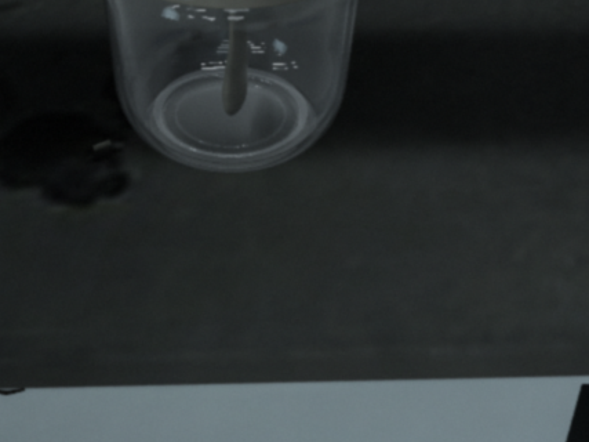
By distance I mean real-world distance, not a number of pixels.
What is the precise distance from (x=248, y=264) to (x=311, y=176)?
0.153 feet

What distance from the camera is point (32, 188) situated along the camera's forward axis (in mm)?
230

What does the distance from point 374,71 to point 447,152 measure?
56mm

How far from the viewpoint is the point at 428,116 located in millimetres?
273

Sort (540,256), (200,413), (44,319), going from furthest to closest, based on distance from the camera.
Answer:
(540,256), (44,319), (200,413)

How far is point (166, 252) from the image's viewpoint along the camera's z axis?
0.701 ft

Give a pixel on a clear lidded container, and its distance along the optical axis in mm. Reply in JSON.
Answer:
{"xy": [229, 82], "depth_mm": 204}

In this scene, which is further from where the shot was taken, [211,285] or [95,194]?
[95,194]

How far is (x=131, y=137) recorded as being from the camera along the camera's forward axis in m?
0.253

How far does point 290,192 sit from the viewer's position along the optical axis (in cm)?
23.7

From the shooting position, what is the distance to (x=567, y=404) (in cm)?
17.2

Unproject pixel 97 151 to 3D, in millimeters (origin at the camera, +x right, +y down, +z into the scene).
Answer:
(-70, -25, 246)

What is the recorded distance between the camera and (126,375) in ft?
0.593

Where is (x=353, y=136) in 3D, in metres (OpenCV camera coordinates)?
(0.021, -0.031, 0.262)

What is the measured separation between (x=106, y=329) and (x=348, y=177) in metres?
0.099

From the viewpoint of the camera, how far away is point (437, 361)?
19.2 cm

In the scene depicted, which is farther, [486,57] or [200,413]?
[486,57]

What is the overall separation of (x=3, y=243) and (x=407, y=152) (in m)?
0.141
